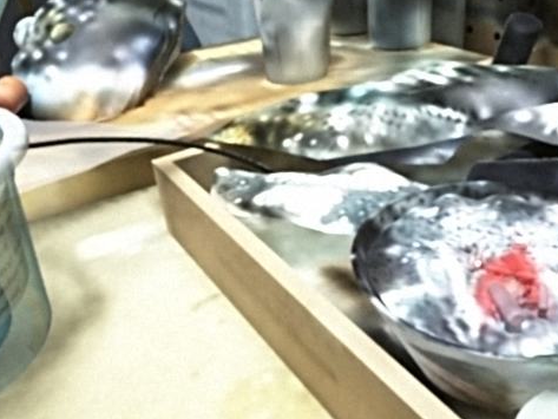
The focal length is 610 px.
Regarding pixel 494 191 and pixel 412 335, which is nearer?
pixel 412 335

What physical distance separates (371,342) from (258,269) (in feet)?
0.152

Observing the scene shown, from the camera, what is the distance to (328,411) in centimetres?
16.6

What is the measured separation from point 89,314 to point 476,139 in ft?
0.657

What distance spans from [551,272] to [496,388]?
0.033 metres

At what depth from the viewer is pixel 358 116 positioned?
0.227 m

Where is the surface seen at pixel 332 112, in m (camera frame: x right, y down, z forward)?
(0.020, -0.037, 0.232)

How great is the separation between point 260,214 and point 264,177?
2.6cm

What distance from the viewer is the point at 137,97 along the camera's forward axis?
0.338 metres

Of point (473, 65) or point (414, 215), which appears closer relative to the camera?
point (414, 215)

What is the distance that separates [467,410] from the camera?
0.160 m

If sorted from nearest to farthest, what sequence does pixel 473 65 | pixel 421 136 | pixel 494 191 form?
pixel 494 191
pixel 421 136
pixel 473 65

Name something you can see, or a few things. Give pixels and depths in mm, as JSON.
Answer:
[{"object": "grey rounded cylinder", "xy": [291, 38], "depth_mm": 338}, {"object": "round metal container", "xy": [522, 373], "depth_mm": 133}]

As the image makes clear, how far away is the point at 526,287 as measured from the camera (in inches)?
5.86

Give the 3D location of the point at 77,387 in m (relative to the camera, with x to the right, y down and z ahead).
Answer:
(-0.060, 0.053, 0.186)

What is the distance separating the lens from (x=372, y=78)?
0.350 meters

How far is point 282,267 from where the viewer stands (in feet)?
0.565

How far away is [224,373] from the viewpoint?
185 mm
